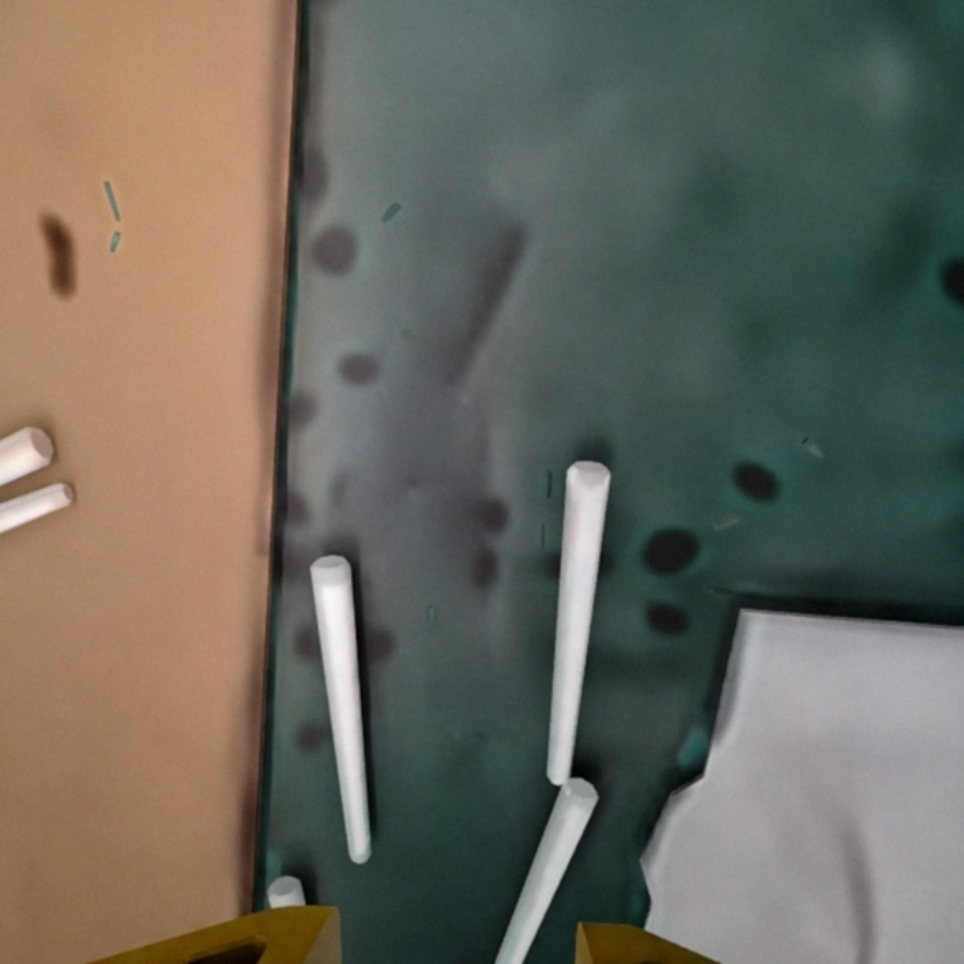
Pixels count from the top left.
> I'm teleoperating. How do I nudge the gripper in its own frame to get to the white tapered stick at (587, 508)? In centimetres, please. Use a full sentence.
It's 1.5 cm to the right, 2.0 cm up and 6.0 cm forward.
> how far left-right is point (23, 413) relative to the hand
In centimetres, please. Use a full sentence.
Measured left/right from the fingertips, point (23, 413) sits 6.5 cm to the left.
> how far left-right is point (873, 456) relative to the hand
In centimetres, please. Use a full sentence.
Measured left/right from the fingertips, point (873, 456) sits 5.5 cm to the right.
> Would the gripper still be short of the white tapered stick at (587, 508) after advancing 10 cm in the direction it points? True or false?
false
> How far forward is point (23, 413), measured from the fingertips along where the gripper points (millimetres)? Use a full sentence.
Looking down the gripper's axis, the fingertips are behind point (23, 413) by 64 mm.
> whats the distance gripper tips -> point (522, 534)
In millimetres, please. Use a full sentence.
The gap from the gripper tips to point (522, 534) is around 68 mm.
